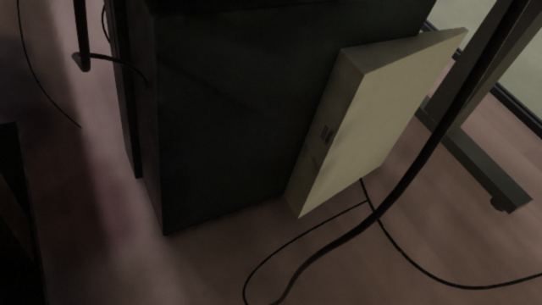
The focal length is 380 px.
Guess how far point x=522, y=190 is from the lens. about 0.912 meters
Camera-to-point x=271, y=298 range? about 0.688 meters
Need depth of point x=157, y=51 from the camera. about 0.406 meters
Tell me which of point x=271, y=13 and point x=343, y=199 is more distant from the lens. point x=343, y=199
